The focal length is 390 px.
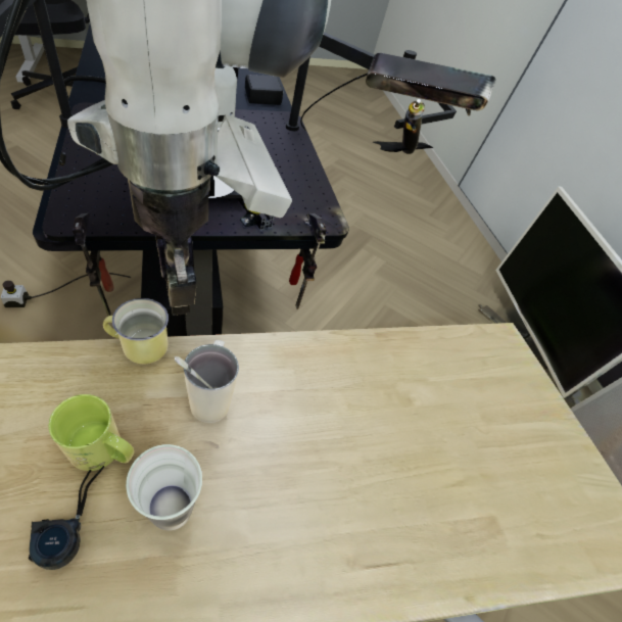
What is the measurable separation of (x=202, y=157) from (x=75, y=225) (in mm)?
556

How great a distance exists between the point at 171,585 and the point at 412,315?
1640mm

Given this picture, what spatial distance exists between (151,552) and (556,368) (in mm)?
1698

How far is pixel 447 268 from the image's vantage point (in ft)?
7.364

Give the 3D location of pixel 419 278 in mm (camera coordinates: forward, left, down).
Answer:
(2138, -512, -139)

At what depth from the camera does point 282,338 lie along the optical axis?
0.804m

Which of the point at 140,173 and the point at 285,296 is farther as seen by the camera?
the point at 285,296

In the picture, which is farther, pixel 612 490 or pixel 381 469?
pixel 612 490

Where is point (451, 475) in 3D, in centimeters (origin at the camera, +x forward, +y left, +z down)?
(68.9, -23.0, 28.5)

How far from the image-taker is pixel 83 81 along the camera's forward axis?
1.222m

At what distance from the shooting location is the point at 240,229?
87.9cm

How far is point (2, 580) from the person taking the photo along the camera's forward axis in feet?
1.367

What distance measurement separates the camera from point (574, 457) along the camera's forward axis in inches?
30.55

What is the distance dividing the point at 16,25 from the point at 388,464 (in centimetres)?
69.9

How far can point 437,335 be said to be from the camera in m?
0.909

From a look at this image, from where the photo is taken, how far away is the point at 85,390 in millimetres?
621

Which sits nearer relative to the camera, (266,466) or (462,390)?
(266,466)
